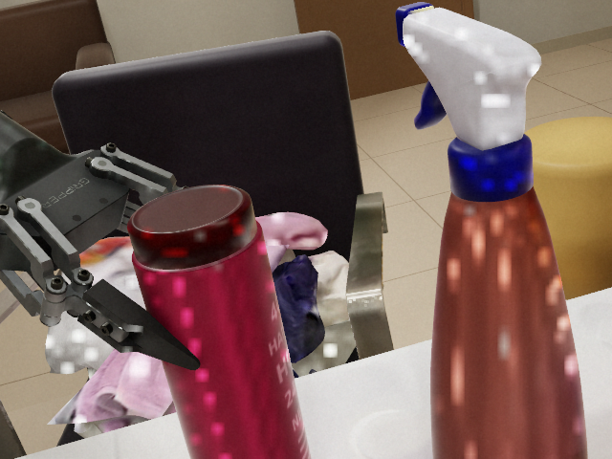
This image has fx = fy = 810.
| the crimson cylindrical container at (215, 307) distance from the point at (187, 78) (inches) | 40.7 |
| viewer distance to the crimson cylindrical container at (215, 307) (inches) | 14.1 |
| range the point at (18, 211) to the point at (112, 392) (inches) | 26.9 |
| the point at (599, 250) z-depth (inches) | 84.0 |
| the reddish-brown spray bottle at (531, 395) depth (inches) | 12.3 |
